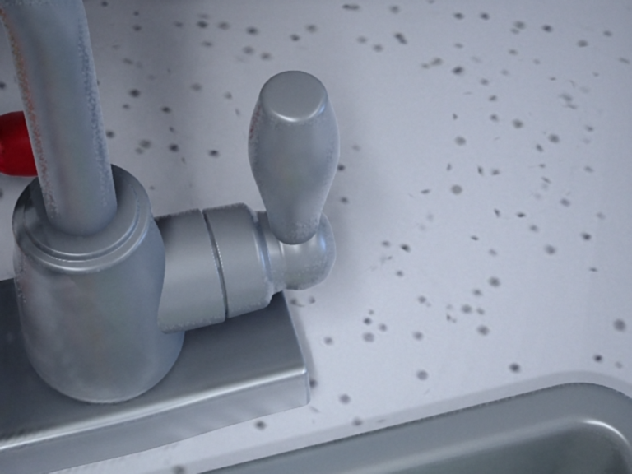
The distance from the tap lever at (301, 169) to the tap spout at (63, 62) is 7.2 cm.
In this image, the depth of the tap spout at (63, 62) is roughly 33.7 cm.
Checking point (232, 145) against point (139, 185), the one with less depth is point (139, 185).
